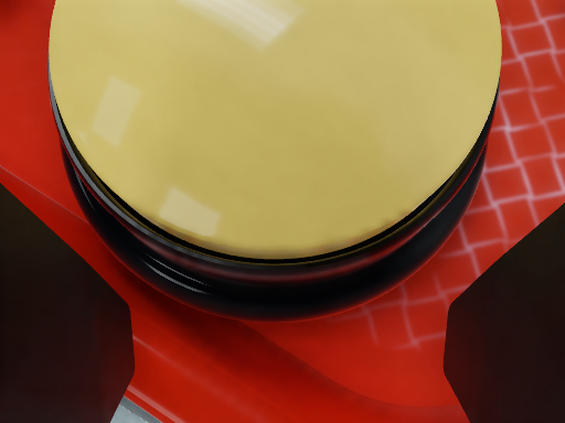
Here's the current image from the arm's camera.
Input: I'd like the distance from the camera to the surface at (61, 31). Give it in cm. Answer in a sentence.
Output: Measured from the camera, the surface at (61, 31) is 7.7 cm away.
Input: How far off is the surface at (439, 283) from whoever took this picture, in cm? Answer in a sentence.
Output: The surface at (439, 283) sits 10.4 cm from the camera.
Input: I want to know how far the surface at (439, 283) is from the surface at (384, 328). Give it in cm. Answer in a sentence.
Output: The real-world distance between the surface at (439, 283) and the surface at (384, 328) is approximately 1.5 cm.
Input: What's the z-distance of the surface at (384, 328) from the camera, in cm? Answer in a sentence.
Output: Seen from the camera, the surface at (384, 328) lies at a depth of 10.2 cm.
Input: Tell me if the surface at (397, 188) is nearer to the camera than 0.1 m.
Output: yes
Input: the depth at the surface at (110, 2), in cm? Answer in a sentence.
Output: Along the camera's viewing axis, the surface at (110, 2) is 7.5 cm out.
